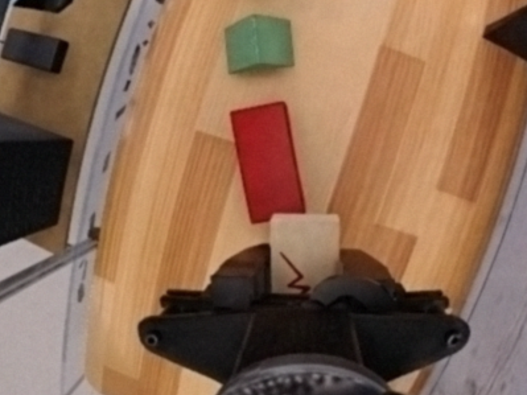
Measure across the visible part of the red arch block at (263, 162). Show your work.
Real span ≈ 2.9 cm
Edge pixels: (240, 167), (295, 157)
Apparent span = √((295 − 240)² + (167 − 157)²) = 56 px
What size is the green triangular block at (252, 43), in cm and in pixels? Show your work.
Real span ≈ 3.9 cm
Edge pixels: (225, 46), (291, 39)
Apparent span = √((291 − 225)² + (46 − 39)²) = 66 px
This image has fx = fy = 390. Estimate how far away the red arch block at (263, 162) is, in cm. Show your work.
Depth = focal length × real span ÷ apparent span = 390 × 2.9 ÷ 56 = 20.2 cm
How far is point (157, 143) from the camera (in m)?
0.229
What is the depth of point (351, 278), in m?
0.114
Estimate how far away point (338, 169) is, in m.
0.233
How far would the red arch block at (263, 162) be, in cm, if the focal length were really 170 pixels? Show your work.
Depth = focal length × real span ÷ apparent span = 170 × 2.9 ÷ 56 = 8.8 cm
